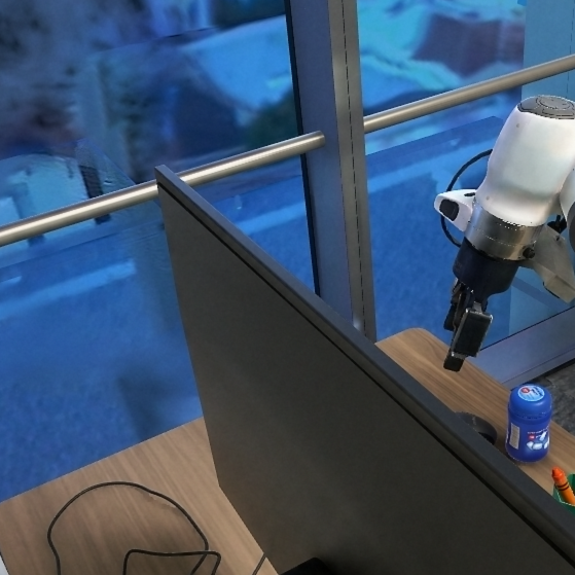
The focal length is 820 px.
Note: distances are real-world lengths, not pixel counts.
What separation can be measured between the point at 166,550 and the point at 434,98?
1.237 m

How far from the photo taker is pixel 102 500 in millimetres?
1128

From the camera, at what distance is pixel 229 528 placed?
3.471 ft

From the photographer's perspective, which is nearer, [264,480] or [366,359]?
[366,359]

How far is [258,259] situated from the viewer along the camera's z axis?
1.970 feet

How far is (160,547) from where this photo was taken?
1042 millimetres

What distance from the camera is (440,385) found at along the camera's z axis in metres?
1.265

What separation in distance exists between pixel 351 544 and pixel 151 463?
0.706 m

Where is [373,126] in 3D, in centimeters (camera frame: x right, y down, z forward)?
(18.9, -35.2, 181.1)

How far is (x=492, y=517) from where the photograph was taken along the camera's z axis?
1.295 ft

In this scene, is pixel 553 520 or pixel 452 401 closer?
pixel 553 520

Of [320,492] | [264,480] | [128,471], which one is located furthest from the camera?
[128,471]

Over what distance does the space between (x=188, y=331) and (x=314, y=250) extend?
127.4 centimetres

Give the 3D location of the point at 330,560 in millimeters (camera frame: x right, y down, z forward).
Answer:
(31, 195, 577)

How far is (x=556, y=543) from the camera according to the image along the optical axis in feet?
1.182

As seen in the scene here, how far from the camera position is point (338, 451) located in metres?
0.516

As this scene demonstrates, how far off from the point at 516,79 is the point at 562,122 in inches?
46.12
